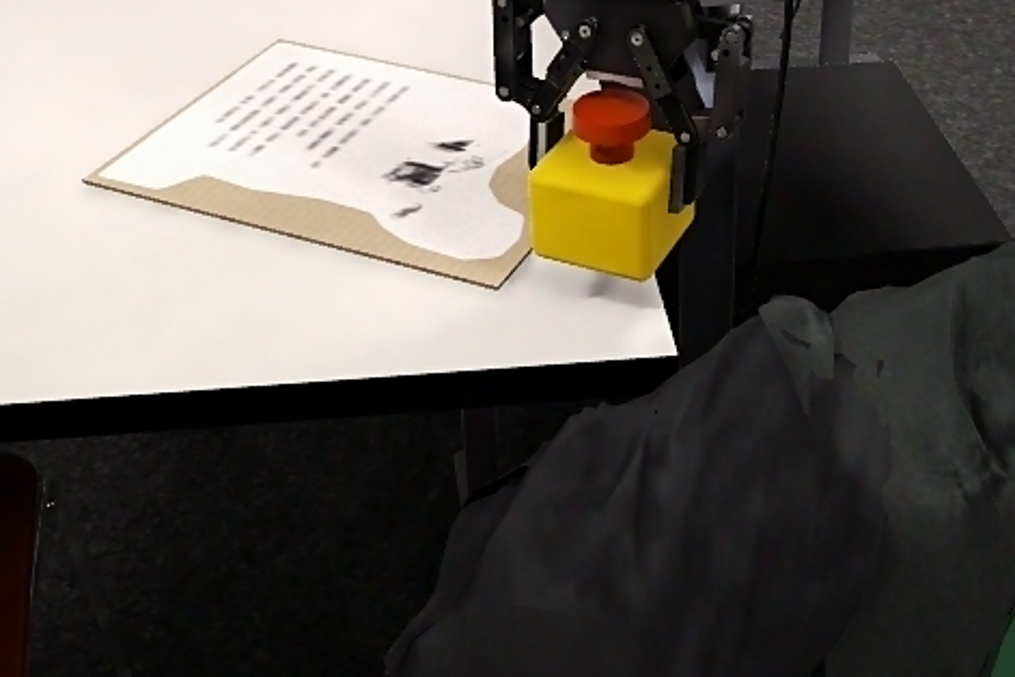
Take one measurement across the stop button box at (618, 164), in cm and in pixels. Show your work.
Real size ≈ 9.5 cm
Edges: (592, 269), (636, 93)
Size in pixels = √((636 - 592)² + (269 - 93)²) = 181 px
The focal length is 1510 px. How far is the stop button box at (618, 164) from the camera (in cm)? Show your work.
Depth = focal length × real size / size in pixels = 1510 × 9.5 / 181 = 79.3 cm
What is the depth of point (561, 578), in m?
0.633
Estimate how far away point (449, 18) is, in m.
1.136
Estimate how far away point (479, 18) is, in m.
1.135
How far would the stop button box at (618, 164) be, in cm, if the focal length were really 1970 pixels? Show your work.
Depth = focal length × real size / size in pixels = 1970 × 9.5 / 181 = 103.4 cm
